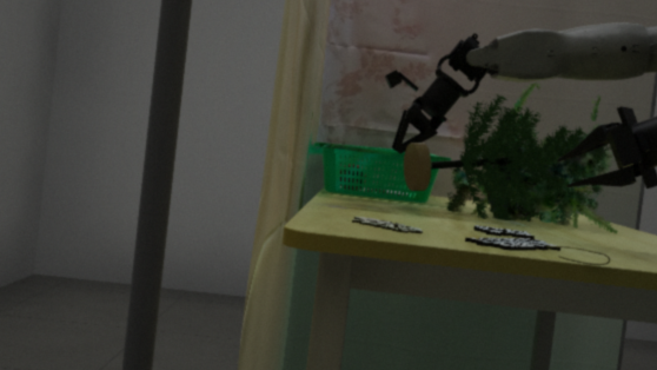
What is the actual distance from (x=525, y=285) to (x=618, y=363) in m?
1.18

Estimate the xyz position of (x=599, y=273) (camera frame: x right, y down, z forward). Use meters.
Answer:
(0.267, 0.088, 0.678)

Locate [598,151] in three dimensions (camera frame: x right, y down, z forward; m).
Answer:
(0.452, -0.056, 1.148)

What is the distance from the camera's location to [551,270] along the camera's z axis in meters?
0.68

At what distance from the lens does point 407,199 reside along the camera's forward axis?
1.34m

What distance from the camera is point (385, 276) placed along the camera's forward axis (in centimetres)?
73.6

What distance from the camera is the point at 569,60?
1247 mm

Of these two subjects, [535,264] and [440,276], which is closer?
[535,264]

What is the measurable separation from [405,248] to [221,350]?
2199mm

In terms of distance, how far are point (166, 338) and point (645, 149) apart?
93.74 inches

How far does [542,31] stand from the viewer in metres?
1.24

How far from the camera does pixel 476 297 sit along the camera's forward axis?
732 millimetres

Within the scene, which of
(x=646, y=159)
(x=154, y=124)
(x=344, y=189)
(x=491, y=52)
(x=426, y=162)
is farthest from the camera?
(x=344, y=189)

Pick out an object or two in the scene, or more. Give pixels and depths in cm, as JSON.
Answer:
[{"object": "small green artificial tree", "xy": [526, 182], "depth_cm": 116.9}, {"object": "green plastic basket", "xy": [391, 156], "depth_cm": 131.4}]

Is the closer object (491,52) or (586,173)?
(586,173)

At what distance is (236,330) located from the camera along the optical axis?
120.31 inches

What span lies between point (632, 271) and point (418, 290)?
21.5 centimetres

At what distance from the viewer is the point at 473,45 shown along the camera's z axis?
1.27 meters
